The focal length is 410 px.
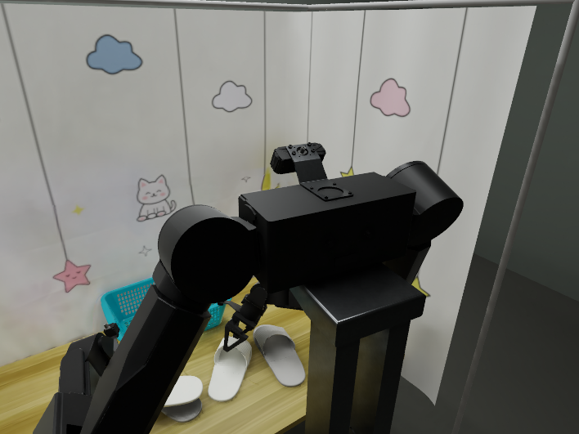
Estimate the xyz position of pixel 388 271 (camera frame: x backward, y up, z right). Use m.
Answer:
(-0.653, -0.087, 0.157)

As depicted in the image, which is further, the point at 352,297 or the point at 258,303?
the point at 258,303

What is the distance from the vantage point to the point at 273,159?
69.3 centimetres

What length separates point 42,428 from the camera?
60.9cm

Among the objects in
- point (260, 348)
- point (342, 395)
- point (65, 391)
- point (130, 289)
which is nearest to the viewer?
point (342, 395)

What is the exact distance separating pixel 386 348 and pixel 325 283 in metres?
0.137

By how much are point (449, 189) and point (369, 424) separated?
1.412 ft

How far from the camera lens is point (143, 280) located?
131.4 centimetres

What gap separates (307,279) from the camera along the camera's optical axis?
61.5 cm

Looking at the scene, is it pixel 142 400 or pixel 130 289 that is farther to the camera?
pixel 130 289

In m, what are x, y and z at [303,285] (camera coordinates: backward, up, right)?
(-0.613, -0.103, 0.021)

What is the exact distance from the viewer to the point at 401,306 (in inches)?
23.06

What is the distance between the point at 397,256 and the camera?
2.264 ft

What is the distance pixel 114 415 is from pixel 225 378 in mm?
600

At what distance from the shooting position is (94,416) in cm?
53.0

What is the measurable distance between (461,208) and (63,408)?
2.381 ft

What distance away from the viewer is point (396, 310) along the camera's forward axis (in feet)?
1.913
